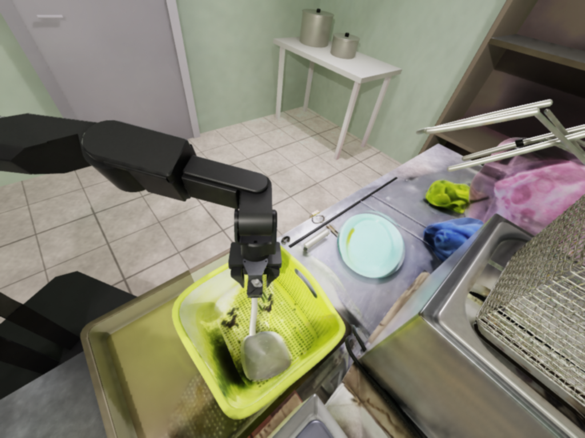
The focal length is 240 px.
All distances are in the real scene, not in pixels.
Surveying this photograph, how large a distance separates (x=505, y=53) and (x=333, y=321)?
5.727 ft

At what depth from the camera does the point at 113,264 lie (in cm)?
152.4

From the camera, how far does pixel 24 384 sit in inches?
35.86

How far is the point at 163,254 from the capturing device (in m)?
1.61

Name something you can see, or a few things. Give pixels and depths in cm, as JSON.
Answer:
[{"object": "green cloth", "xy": [452, 194], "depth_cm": 90.2}, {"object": "steel fryer", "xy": [402, 351], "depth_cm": 32.2}, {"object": "black power cords", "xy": [365, 373], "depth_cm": 41.8}, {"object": "steel spatula", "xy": [277, 358], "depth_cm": 50.9}]

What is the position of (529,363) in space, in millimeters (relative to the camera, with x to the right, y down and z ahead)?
(254, 155, 261)

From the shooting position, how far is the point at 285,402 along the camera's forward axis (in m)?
0.38

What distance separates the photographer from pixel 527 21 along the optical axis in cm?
121.7

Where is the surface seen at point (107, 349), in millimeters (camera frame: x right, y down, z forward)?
(-371, 262, 490)

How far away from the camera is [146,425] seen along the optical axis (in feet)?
1.39

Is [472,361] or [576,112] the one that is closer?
[472,361]

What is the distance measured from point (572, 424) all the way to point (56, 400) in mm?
714

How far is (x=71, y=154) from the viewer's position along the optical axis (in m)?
0.46

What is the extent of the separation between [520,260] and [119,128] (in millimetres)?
641

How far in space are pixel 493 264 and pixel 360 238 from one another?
1.344ft

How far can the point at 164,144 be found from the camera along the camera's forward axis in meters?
0.42

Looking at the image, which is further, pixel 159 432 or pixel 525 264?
pixel 159 432
